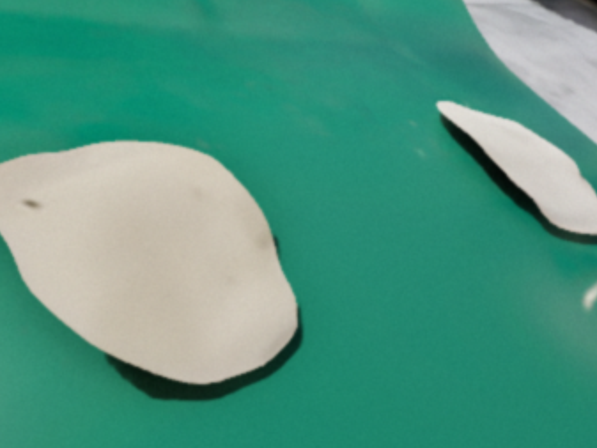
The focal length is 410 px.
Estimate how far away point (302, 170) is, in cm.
10.5
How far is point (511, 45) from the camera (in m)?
0.248
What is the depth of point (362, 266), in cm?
9.1
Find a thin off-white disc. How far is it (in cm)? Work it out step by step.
Location: (193, 291)
Opposite edges: (53, 311), (245, 191)
Span in pixels = sqrt((245 - 53)^2 + (311 - 191)^2) = 226 px
Real span: about 3.9 cm
Distance = focal length * real span / span in pixels = 410 * 3.9 / 226 = 7.1 cm
